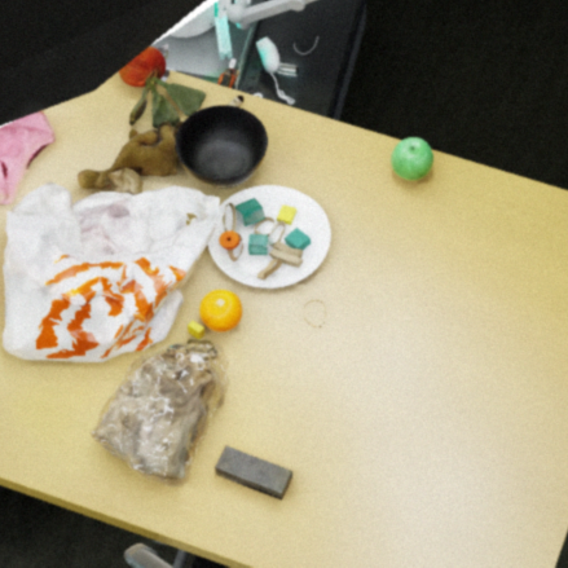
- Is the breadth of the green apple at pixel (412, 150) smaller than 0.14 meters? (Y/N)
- Y.
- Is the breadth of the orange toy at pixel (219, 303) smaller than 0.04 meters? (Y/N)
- N.
